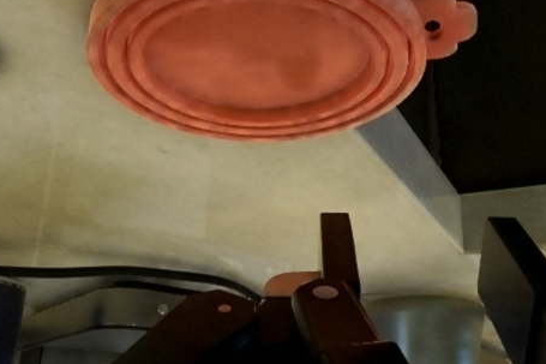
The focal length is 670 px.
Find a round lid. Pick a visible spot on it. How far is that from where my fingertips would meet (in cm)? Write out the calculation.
Where the fingertips would meet: pixel (412, 250), depth ≈ 16.7 cm
Round lid: pixel (175, 11), depth ≈ 16.2 cm
Forward = object depth - fingertip depth = 16.2 - 16.7 = -0.5 cm
Right of the fingertips ≈ -5.9 cm
Down from the fingertips ≈ -5.9 cm
Straight-line distance = √(forward² + right² + down²) = √((-0.5)² + (-5.9)² + (-5.9)²) = 8.4 cm
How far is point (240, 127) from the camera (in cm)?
22.2
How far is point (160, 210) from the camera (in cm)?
34.3
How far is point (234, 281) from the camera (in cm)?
48.4
